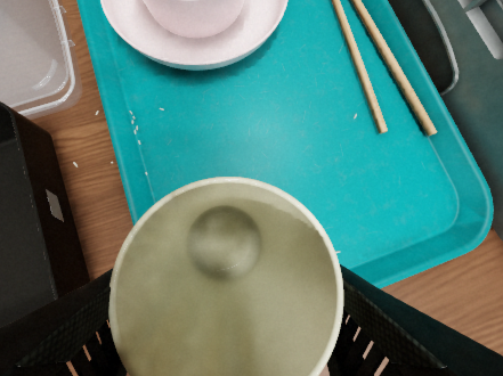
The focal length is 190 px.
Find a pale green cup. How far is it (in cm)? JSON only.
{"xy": [262, 288], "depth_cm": 11.0}
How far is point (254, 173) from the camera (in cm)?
18.4
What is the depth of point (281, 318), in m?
0.085
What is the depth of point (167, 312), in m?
0.085
